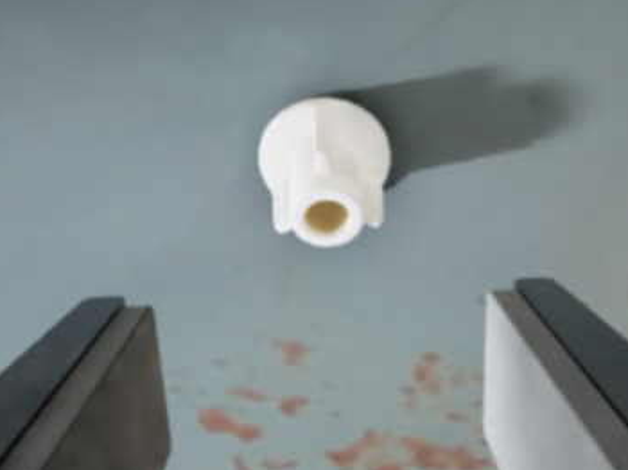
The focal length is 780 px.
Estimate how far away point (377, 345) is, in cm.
18.4
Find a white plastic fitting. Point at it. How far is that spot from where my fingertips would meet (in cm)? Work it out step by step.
Where the fingertips would meet: pixel (325, 370), depth ≈ 8.7 cm
White plastic fitting: pixel (318, 189), depth ≈ 12.6 cm
Ahead = object depth - fingertip depth = 12.6 - 8.7 = 3.9 cm
Right of the fingertips ≈ -0.3 cm
Down from the fingertips ≈ -2.8 cm
Total distance = sqrt(ahead^2 + right^2 + down^2) = sqrt(3.9^2 + (-0.3)^2 + (-2.8)^2) = 4.8 cm
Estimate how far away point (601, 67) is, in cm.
13.4
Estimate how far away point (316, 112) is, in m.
0.132
